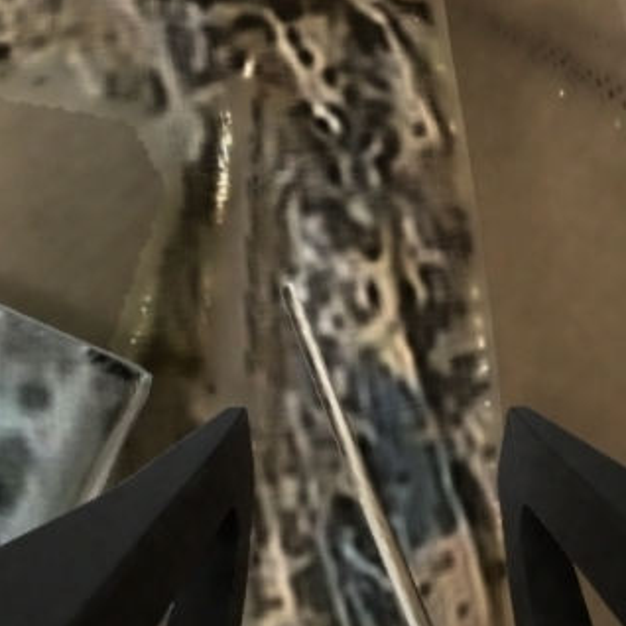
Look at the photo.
Prompt: Tell me the distance from the viewpoint to the stray brush seen at 365,479.
Response: It's about 14.3 cm away.

Prompt: How far into the scene is pixel 508,317, counting from the camera?
Response: Somewhere near 14.7 cm.

Prompt: how far is it the stray brush seen at 365,479 to pixel 550,111
Response: approx 9.0 cm

Prompt: How far is pixel 93,465 from where the picture was taken?
Response: Close to 11.3 cm.

